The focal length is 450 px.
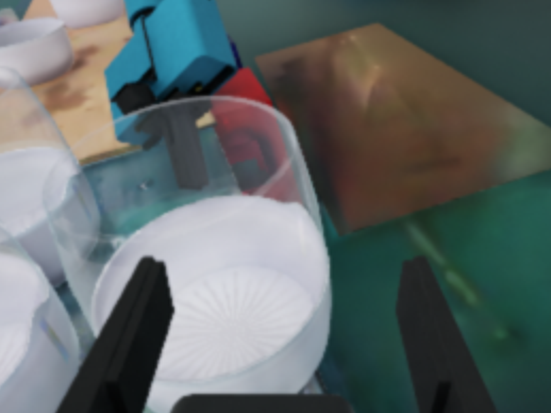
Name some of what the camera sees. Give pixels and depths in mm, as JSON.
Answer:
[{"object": "white oval container", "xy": [43, 62], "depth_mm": 796}]

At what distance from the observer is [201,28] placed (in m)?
0.375

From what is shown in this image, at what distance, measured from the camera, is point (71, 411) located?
0.327 feet

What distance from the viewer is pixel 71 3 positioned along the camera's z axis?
1030mm

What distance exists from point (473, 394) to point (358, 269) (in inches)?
50.63

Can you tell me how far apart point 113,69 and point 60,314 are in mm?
245

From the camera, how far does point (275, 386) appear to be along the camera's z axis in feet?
0.919

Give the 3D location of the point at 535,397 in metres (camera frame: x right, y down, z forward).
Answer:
(0.586, 0.424, 1.005)

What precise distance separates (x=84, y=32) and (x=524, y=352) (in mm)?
1300

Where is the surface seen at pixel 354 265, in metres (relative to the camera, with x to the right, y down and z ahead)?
(0.246, 0.175, 1.373)

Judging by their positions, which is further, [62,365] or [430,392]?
[62,365]

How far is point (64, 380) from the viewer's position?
1.072ft

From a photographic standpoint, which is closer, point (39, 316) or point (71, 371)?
point (39, 316)

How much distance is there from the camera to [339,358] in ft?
3.777

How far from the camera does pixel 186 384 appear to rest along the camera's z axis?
0.256 metres

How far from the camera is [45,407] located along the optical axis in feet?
1.015

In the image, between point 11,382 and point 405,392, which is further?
point 405,392

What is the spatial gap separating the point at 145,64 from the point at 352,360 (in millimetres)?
946
